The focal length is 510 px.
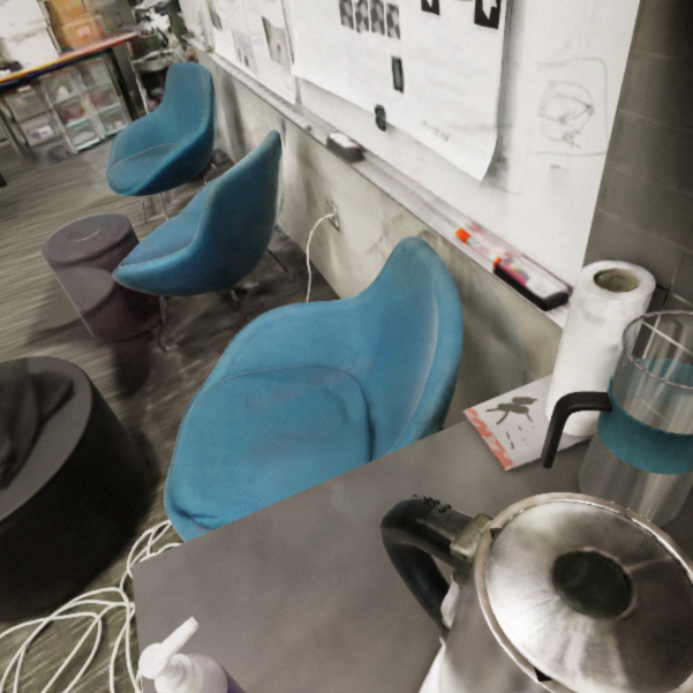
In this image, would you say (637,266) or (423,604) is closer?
(423,604)

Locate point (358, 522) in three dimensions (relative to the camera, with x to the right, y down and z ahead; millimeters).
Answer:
(12, 203, 576)

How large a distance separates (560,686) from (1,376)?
1.826 metres

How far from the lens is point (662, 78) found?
0.445 meters

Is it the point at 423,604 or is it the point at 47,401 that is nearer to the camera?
the point at 423,604

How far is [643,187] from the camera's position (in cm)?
49.6

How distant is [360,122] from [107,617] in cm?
155.3

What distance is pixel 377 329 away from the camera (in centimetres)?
136.2

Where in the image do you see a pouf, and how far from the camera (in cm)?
(50, 466), 128.5 cm

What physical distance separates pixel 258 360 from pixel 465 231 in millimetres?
721

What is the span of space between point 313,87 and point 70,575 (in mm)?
1657

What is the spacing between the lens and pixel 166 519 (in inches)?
62.97

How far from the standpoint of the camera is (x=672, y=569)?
0.278 meters

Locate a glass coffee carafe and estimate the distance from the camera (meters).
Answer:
(676, 430), 0.433 meters

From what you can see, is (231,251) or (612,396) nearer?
(612,396)

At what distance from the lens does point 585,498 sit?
0.315 m

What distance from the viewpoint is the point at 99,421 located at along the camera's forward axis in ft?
4.777

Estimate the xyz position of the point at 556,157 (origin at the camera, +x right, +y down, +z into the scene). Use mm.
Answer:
(314, -283, 796)

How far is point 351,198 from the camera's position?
1.754m
